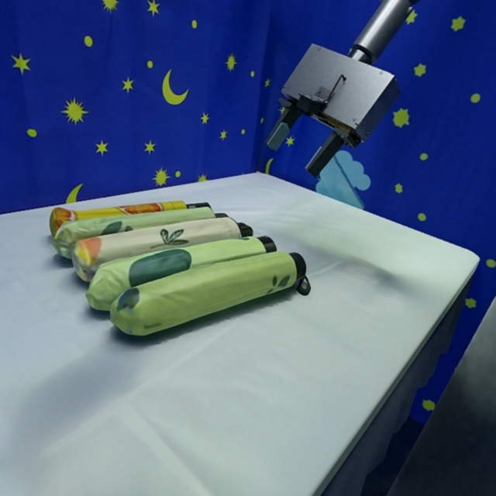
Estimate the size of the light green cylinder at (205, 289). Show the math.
True span ≈ 23.7 cm
Edges: (110, 320), (294, 261)
Span in pixels = √((294 − 110)² + (320 − 261)²) = 193 px
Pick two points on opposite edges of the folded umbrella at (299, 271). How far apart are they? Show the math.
True span ≈ 6.2 cm
Edges: (295, 252), (305, 296)
Span in pixels = √((305 − 295)² + (296 − 252)²) = 45 px
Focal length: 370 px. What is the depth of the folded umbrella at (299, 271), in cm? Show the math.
Depth = focal length × true span / span in pixels = 370 × 6.2 / 45 = 51.0 cm
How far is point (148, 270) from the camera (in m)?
0.424
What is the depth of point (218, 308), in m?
0.427
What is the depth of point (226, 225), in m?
0.557
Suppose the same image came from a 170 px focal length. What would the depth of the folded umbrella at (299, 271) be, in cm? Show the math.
Depth = focal length × true span / span in pixels = 170 × 6.2 / 45 = 23.4 cm
